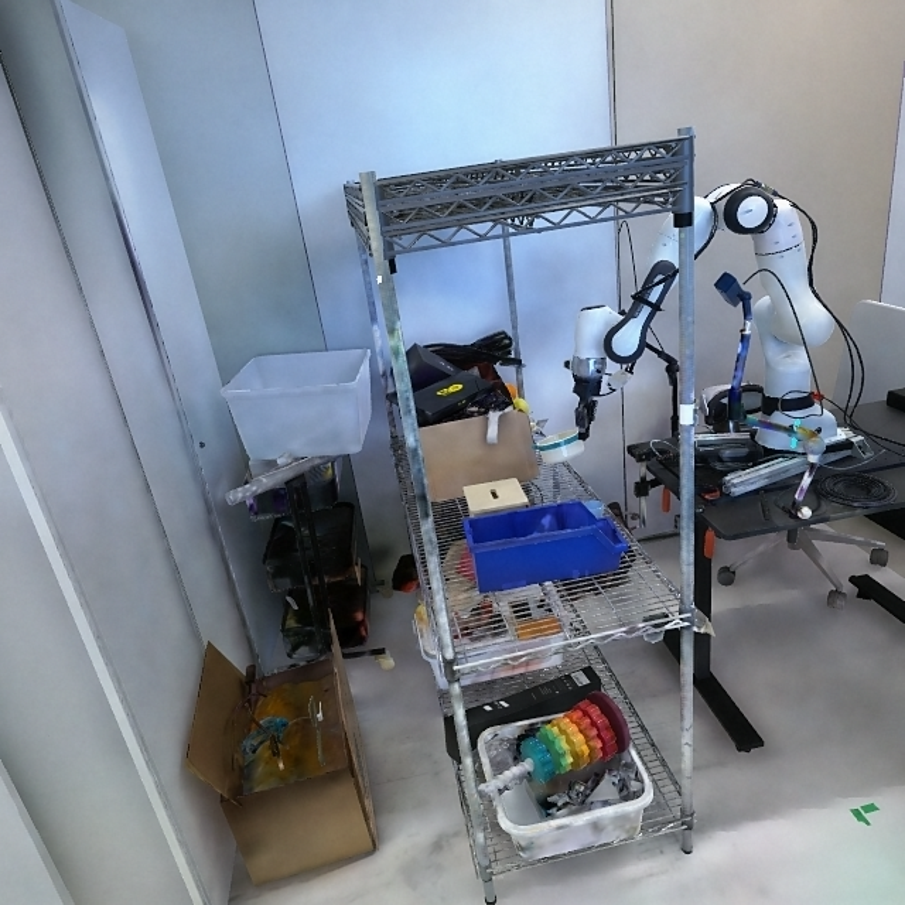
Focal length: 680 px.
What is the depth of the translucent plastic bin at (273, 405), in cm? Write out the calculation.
Actual span ≈ 47.5 cm
Edges: (230, 410), (370, 400)
Span in the image = √((370 − 230)² + (410 − 400)²) = 140 px
Depth = focal length × actual span ÷ span in the image = 680 × 47.5 ÷ 140 = 230.7 cm
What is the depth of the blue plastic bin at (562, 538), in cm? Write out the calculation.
Actual span ≈ 17.8 cm
Edges: (540, 506), (552, 581)
Span in the image = √((552 − 540)² + (581 − 506)²) = 76 px
Depth = focal length × actual span ÷ span in the image = 680 × 17.8 ÷ 76 = 159.3 cm
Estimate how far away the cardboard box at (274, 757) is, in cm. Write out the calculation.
Actual span ≈ 54.8 cm
Edges: (251, 664), (303, 870)
Span in the image = √((303 − 251)² + (870 − 664)²) = 212 px
Depth = focal length × actual span ÷ span in the image = 680 × 54.8 ÷ 212 = 175.8 cm
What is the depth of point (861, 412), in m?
2.155
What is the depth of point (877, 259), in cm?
273.7
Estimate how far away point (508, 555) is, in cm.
151.6
